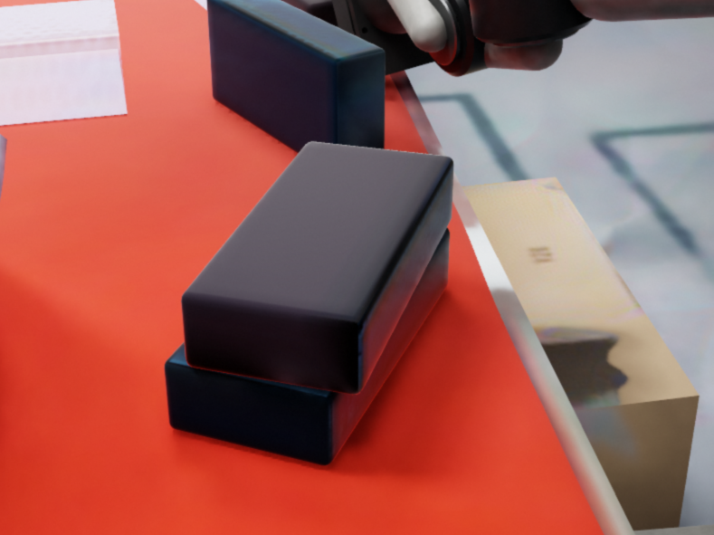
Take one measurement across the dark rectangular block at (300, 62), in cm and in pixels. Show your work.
Real size ~ 7.9 cm
Endpoints: (266, 133), (321, 19)
Apparent size = sqrt((321 - 266)**2 + (133 - 19)**2) = 127 px
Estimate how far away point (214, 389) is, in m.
0.503
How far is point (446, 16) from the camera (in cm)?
71.2
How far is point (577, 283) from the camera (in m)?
1.564
